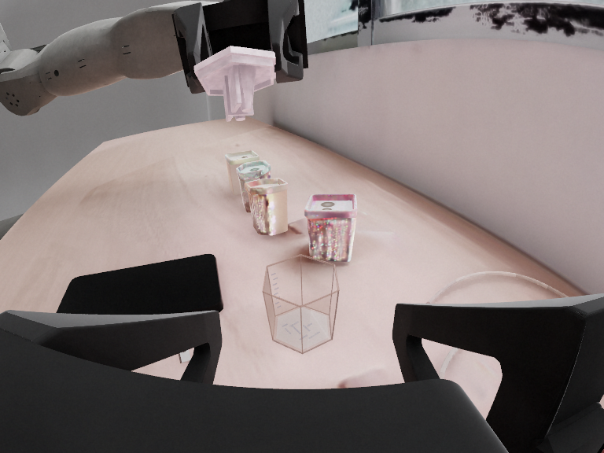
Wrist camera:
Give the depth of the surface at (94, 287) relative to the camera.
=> Approx. 20.4 cm
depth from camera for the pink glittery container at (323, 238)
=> Approx. 23.8 cm
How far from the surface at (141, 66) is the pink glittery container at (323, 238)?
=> Approx. 29.1 cm
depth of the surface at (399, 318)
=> Approx. 9.4 cm
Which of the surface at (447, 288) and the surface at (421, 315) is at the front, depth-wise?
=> The surface at (421, 315)
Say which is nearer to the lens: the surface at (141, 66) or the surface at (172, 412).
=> The surface at (172, 412)
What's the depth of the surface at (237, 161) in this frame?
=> Approx. 36.1 cm
